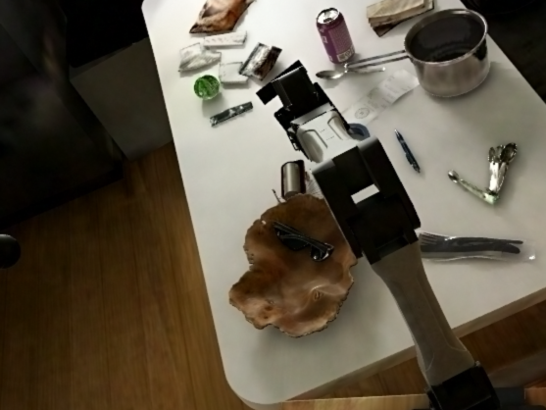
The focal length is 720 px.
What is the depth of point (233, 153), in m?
1.645
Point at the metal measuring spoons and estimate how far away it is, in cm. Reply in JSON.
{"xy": [501, 152], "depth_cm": 137.5}
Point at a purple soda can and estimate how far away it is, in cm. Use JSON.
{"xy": [344, 49], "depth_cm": 168.2}
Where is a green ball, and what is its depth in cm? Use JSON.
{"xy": [206, 89], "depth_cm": 176.8}
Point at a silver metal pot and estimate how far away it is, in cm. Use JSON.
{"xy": [440, 44], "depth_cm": 160.0}
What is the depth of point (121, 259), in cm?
264.0
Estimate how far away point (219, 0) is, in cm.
202.9
